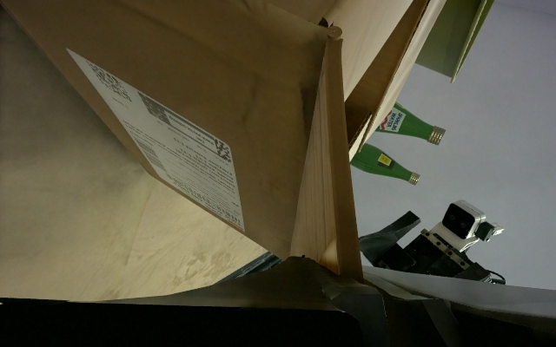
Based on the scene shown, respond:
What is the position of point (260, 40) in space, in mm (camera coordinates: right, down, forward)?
(-3, -24, 60)

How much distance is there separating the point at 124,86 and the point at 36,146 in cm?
10.1

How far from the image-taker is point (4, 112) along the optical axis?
0.164 metres

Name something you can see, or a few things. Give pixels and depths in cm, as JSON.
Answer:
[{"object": "green glass water bottle", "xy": [376, 162], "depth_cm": 77.4}]

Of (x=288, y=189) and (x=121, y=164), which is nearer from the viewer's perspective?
(x=288, y=189)

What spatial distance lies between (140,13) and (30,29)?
0.088 metres

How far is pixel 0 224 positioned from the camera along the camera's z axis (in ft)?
0.612

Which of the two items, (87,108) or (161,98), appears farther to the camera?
(87,108)

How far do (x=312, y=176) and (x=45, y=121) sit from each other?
0.180m

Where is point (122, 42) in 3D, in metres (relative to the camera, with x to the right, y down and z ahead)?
(-0.044, -0.037, 0.094)

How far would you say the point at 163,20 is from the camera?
7.3cm

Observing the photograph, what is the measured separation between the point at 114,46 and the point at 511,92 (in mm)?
948

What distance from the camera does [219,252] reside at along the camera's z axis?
0.464 m

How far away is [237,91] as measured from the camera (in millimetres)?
79

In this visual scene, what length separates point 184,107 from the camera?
0.350 ft

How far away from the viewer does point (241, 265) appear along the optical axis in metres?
0.566

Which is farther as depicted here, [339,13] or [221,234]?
[221,234]

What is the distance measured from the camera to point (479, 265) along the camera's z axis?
416mm
